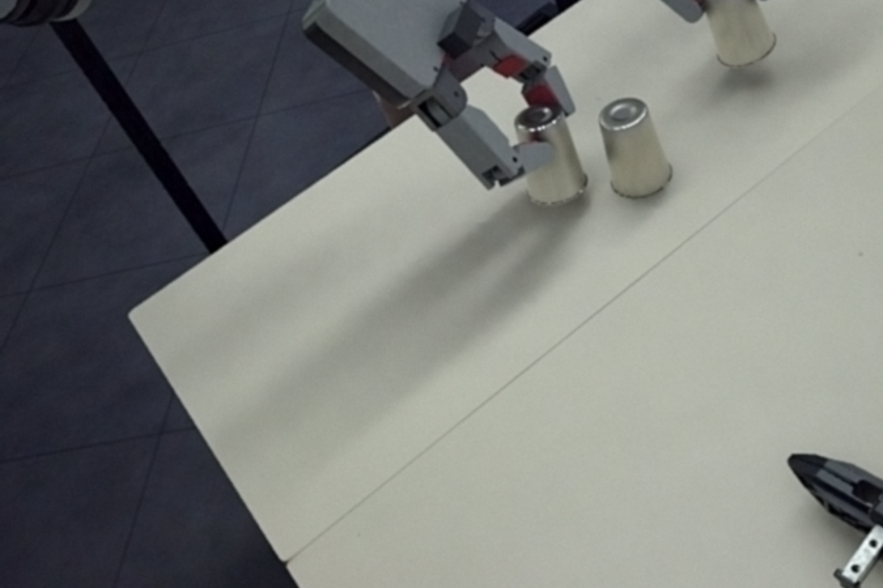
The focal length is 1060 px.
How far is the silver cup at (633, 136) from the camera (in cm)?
100.8
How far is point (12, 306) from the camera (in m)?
2.531
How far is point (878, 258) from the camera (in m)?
0.874
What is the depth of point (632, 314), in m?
0.910
